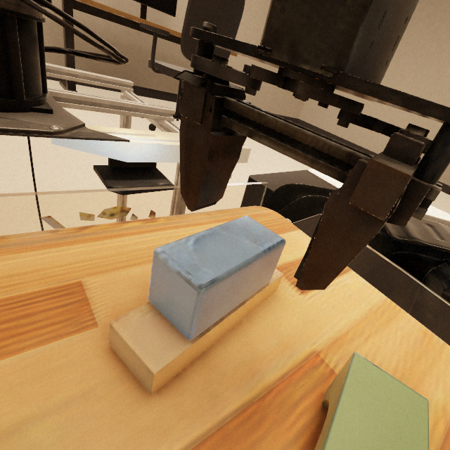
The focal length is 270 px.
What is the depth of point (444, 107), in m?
0.065
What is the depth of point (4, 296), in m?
0.118
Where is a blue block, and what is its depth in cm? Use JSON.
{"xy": [193, 298], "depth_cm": 9.7}
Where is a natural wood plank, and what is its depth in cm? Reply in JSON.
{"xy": [152, 332], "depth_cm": 10.7}
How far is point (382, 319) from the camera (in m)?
0.177
